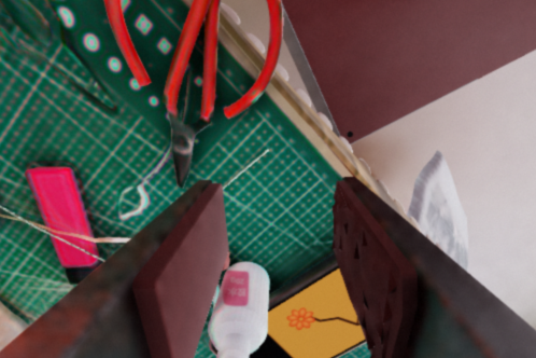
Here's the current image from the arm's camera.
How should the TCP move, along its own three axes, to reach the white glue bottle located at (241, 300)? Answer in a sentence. That's 2.2 centimeters to the left, 7.5 centimeters down and 5.2 centimeters forward.
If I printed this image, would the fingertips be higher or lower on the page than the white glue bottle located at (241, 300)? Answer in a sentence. In the image, the fingertips appear higher than the white glue bottle located at (241, 300).
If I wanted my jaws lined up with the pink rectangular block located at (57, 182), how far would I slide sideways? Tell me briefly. Should be 13.0 centimeters to the left.
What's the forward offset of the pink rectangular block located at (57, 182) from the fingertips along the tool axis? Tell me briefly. 8.4 centimeters forward.
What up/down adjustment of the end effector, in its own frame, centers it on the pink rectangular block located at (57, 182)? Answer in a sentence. In the gripper's own frame, the vertical correction needed to align with the pink rectangular block located at (57, 182) is 1.5 centimeters down.
